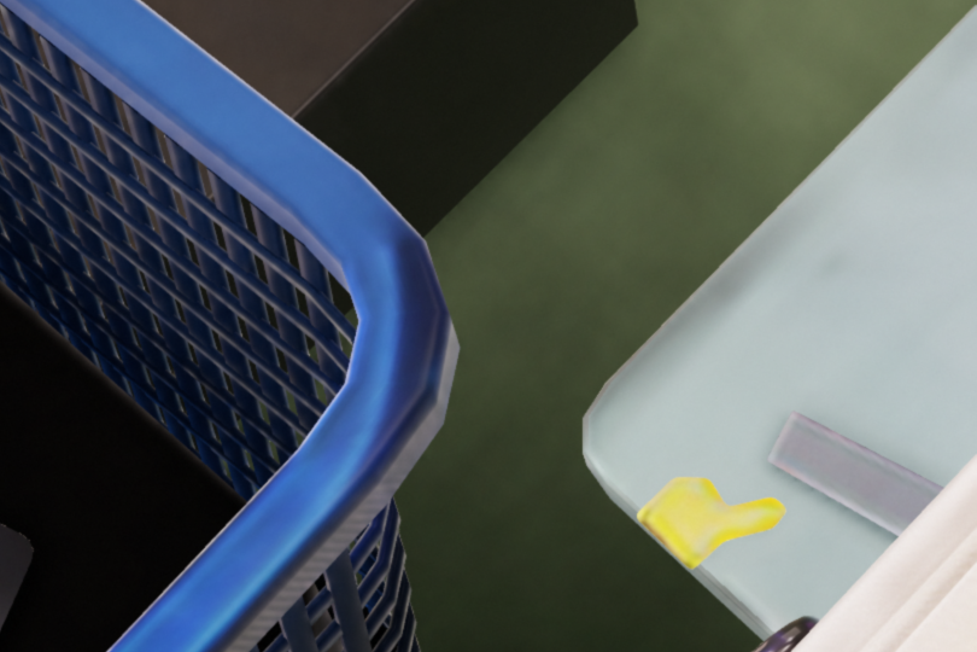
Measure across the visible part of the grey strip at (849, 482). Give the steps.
Physical size ≈ 1.9 cm
Edge pixels: (839, 503), (868, 448)
Apparent size = √((868 - 839)² + (503 - 448)²) = 62 px
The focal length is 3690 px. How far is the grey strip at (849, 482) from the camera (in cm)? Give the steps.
Distance = focal length × physical size / apparent size = 3690 × 1.9 / 62 = 113.1 cm
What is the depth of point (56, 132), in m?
1.278
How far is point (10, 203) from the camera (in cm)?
140.6
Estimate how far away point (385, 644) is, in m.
1.328
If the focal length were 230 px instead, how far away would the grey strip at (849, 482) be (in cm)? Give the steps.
Distance = focal length × physical size / apparent size = 230 × 1.9 / 62 = 7.0 cm
